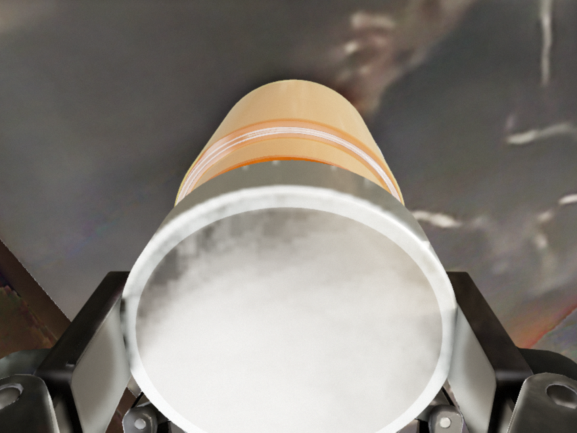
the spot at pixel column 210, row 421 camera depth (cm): 11.5
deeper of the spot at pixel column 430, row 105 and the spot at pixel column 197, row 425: spot at pixel column 430, row 105
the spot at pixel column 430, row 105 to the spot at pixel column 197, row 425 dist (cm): 17.9
